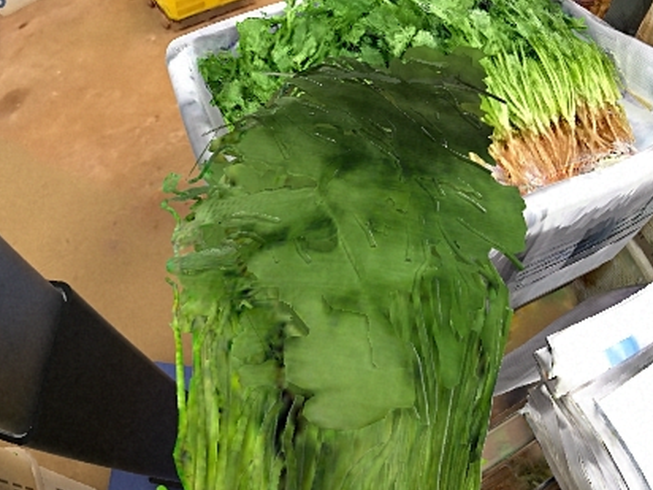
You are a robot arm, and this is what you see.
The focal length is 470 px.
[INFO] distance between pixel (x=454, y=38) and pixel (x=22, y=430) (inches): 22.5
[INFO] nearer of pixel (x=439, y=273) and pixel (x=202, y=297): pixel (x=439, y=273)
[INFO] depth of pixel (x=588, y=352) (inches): 11.6
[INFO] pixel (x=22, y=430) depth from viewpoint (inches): 13.5
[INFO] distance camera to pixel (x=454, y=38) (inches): 18.2
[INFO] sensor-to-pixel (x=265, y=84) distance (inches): 18.9
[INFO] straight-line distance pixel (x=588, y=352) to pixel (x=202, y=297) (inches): 10.7
